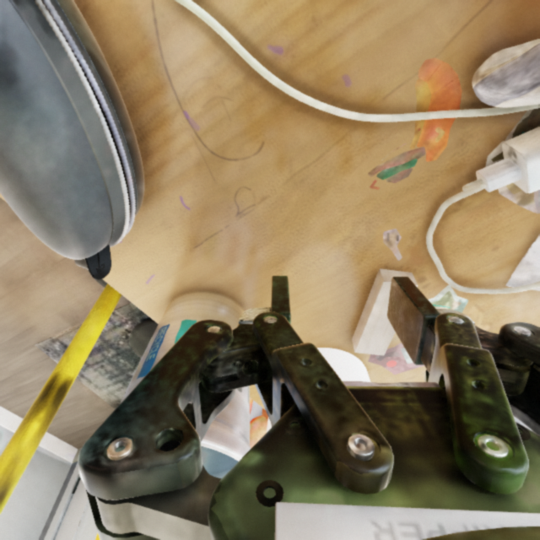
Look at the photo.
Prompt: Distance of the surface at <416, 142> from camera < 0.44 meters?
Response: yep

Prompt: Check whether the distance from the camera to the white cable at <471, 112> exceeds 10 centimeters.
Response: yep

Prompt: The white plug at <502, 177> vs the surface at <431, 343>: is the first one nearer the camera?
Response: nope

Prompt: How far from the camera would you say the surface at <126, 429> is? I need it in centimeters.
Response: 7.9 centimeters

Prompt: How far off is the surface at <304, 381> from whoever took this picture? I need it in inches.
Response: 3.4 inches

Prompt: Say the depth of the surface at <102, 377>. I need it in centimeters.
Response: 186.8 centimeters

